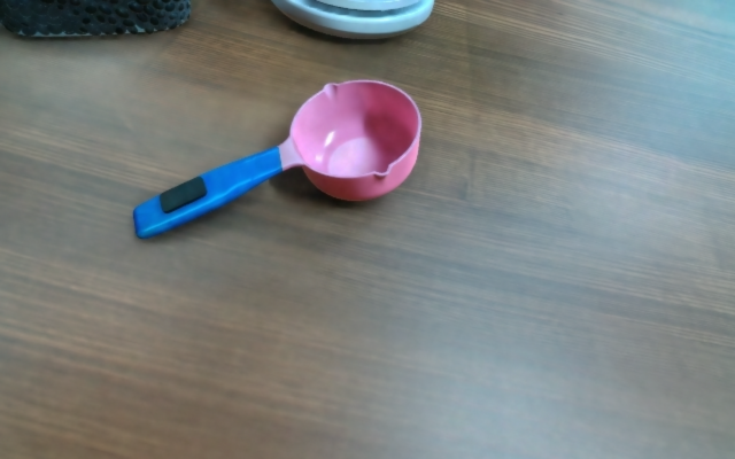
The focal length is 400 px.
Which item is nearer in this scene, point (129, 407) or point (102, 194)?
point (129, 407)

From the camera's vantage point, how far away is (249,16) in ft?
1.108

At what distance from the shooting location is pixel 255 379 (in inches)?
7.00

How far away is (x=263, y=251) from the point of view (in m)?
0.214

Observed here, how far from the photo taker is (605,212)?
0.865ft

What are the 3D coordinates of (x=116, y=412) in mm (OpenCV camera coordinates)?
(-103, 75, 164)

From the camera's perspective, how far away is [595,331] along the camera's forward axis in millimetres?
213

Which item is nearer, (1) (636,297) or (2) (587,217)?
(1) (636,297)

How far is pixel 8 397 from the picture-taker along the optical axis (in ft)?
0.530

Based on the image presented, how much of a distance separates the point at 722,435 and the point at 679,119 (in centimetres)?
25.6

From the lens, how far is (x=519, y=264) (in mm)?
231

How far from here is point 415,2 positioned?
0.325 m

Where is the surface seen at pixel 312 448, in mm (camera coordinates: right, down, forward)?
(-23, 91, 166)

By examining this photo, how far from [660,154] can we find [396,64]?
0.709 feet

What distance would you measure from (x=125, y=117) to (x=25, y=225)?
3.48 inches

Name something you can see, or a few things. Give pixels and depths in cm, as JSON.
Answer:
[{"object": "pink scoop", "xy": [368, 132], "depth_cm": 26.1}]

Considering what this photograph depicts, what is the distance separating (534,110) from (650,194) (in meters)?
0.103

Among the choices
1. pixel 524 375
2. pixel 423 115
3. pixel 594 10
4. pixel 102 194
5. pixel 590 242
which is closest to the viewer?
pixel 524 375
